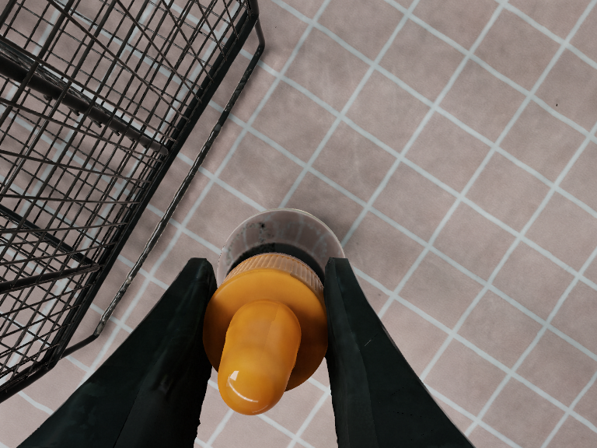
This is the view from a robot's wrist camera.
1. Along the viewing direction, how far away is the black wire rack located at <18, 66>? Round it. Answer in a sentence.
The depth is 0.09 metres.
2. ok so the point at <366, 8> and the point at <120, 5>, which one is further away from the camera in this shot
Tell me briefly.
The point at <366, 8>, I'd say.
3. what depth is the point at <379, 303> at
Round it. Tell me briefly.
Close to 0.24 metres.
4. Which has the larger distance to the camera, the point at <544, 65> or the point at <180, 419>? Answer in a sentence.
The point at <544, 65> is farther.
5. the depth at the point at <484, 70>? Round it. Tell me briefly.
0.23 metres or so.
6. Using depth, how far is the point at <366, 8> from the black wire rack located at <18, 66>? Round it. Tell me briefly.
Best guess: 0.21 metres.
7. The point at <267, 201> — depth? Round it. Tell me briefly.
0.24 metres, roughly.
